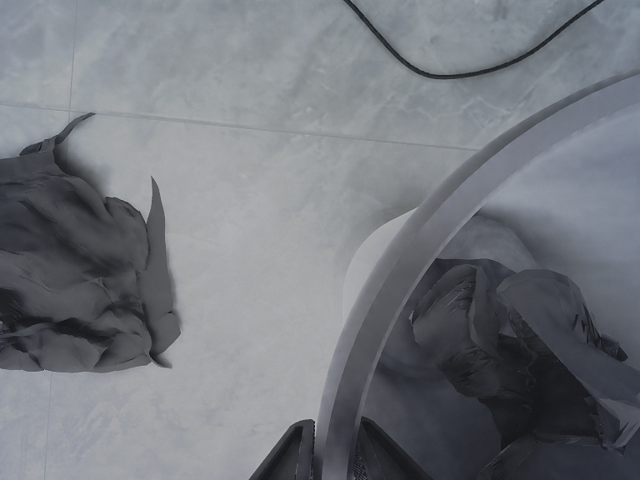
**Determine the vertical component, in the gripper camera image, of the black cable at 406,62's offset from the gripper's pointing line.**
up by 33.1 cm

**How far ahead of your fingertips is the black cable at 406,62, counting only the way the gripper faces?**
27.0 cm

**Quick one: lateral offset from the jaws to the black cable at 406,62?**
right by 10.8 cm

